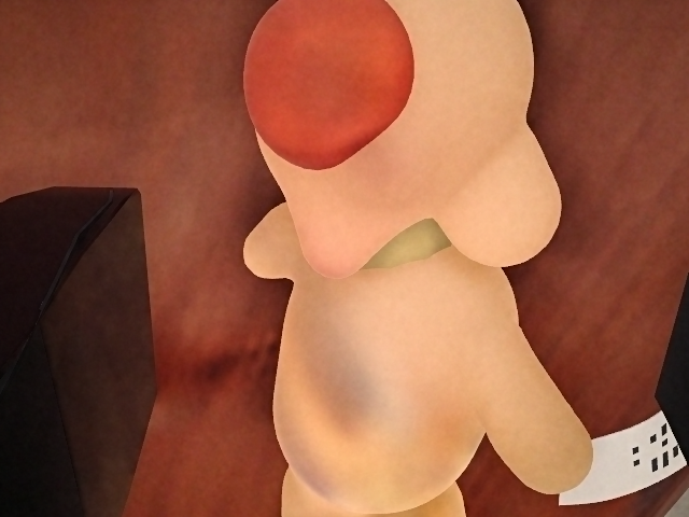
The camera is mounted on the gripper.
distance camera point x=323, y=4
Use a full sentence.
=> The depth of point x=323, y=4 is 0.062m.
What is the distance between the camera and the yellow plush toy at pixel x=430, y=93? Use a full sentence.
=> Looking through the camera, the yellow plush toy at pixel x=430, y=93 is about 0.066m away.
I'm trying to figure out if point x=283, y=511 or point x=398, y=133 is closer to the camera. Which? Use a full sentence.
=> Out of point x=283, y=511 and point x=398, y=133, closest to the camera is point x=398, y=133.
